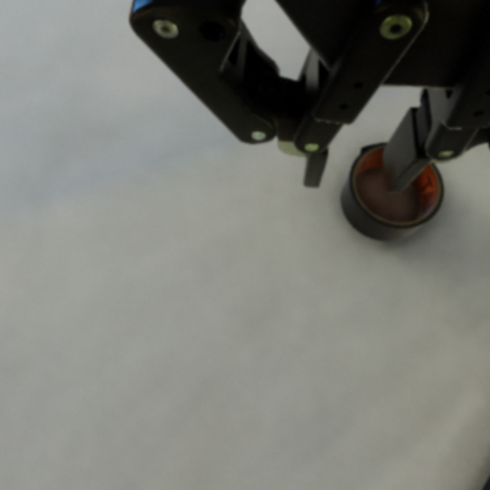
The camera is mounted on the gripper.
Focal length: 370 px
Query: Tell me how much farther the gripper must advance to line up with the small black tape roll located at x=364, y=219.
Result: About 0.025 m.
Query: Is the point at x=3, y=19 beyond where the jaws end up after a 0.082 m advance along their pointing direction?
Result: No.
Query: Along the approach axis, how far is the point at x=196, y=441 ahead of the jaws?
Result: About 0.046 m.
Query: How far do I shift left or right to line up with the small black tape roll located at x=364, y=219?
Result: 0.011 m right.
Query: Does the end effector need a leftward or rightward shift to align with the point at x=3, y=19?
Result: Left.
Query: In the image from the wrist camera, what shift lines the gripper up on the point at x=196, y=441?
Result: 0.072 m left, 0.117 m down.
